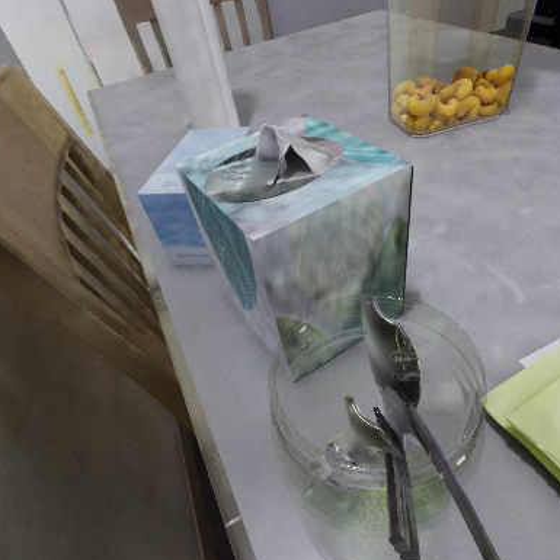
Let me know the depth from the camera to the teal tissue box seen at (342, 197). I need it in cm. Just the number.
21.6
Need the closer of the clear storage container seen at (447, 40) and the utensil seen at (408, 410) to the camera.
utensil
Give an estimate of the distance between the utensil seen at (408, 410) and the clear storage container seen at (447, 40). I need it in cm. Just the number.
49.1
